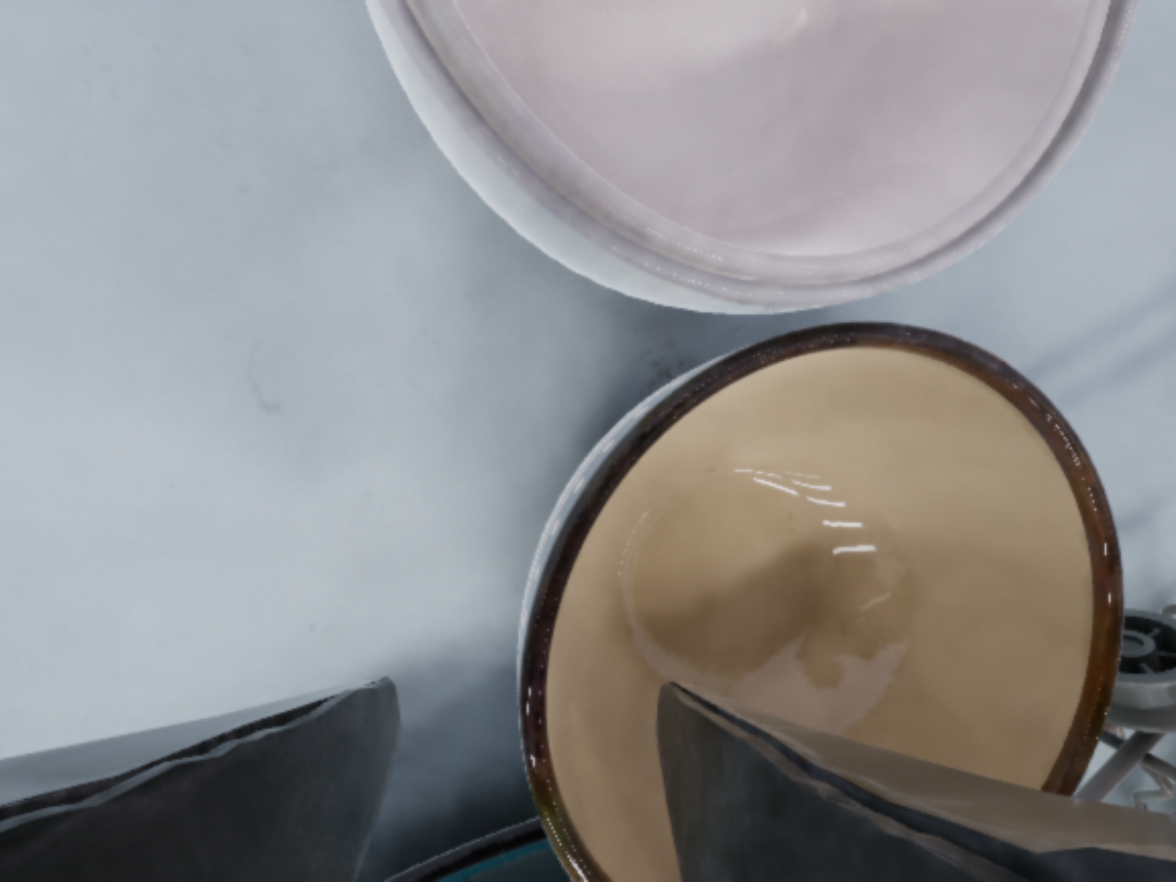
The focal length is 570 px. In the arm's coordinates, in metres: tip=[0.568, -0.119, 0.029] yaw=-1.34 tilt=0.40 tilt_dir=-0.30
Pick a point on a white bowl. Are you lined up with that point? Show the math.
White bowl: pixel (478, 150)
Going straight down, the gripper lands at: (520, 645)
Offset right in the picture ≈ -0.008 m
Offset up in the picture ≈ 0.074 m
Picture right, in the arm's axes = (cos(yaw), sin(yaw)) = (cos(-1.34), sin(-1.34)) = (0.229, -0.973)
Picture up, in the arm's axes = (-sin(yaw), cos(yaw)) = (0.973, 0.229)
Move = offset right * picture right + offset up * picture up = -0.008 * (0.229, -0.973) + 0.074 * (0.973, 0.229) = (0.070, 0.025) m
Goal = tip + move = (0.568, -0.119) + (0.070, 0.025) = (0.638, -0.094) m
Distance to move = sqrt(0.070^2 + 0.025^2) = 0.074 m
Lined up (within 0.02 m)? 0.074 >= 0.02, so no
